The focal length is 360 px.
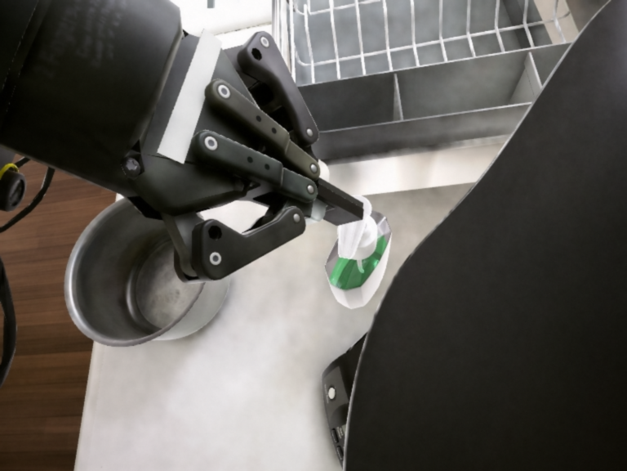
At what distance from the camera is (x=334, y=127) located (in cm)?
34.6

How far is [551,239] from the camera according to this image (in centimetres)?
7.4

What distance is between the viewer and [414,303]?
8.0cm

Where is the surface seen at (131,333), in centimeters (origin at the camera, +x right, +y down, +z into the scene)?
(-19.0, 10.2, 38.0)

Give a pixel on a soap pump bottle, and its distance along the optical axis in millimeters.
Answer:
(351, 269), 285 millimeters

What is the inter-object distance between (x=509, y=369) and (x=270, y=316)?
340mm

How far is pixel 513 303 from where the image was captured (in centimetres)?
7.2

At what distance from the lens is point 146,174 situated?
0.130 meters

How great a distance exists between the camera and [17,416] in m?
1.372

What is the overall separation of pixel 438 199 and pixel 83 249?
381 millimetres

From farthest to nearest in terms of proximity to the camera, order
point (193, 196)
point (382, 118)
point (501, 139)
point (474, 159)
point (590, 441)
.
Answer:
point (382, 118), point (474, 159), point (501, 139), point (193, 196), point (590, 441)

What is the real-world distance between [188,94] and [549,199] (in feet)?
0.428

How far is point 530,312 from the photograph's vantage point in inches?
2.77

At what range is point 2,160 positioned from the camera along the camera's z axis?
0.576 ft

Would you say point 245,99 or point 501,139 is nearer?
point 245,99

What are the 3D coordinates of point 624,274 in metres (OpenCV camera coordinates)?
(0.058, 0.007, 0.067)

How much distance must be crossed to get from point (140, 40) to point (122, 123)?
0.083ft

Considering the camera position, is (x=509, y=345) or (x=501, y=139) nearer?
(x=509, y=345)
